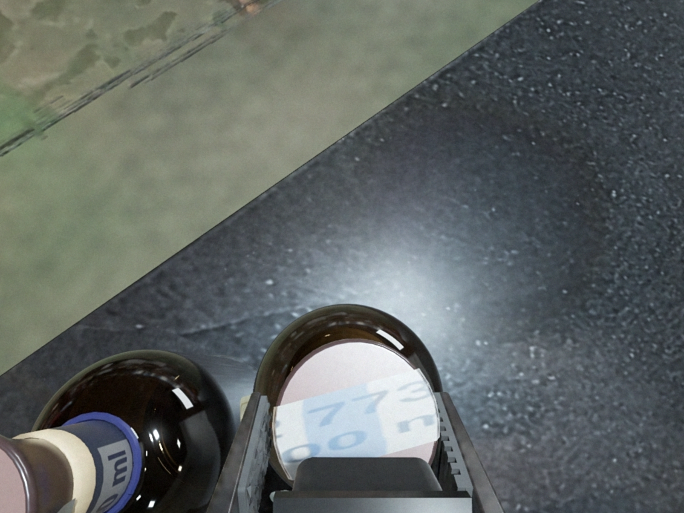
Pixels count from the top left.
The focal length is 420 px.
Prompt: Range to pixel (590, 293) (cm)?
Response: Approximately 36 cm

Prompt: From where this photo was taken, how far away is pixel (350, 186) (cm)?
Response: Approximately 39 cm

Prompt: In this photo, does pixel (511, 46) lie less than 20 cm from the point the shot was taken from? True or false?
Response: False

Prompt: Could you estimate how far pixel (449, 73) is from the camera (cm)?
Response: Approximately 42 cm

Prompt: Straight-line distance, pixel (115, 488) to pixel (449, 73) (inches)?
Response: Approximately 17 in

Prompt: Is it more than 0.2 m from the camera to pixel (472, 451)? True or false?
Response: False

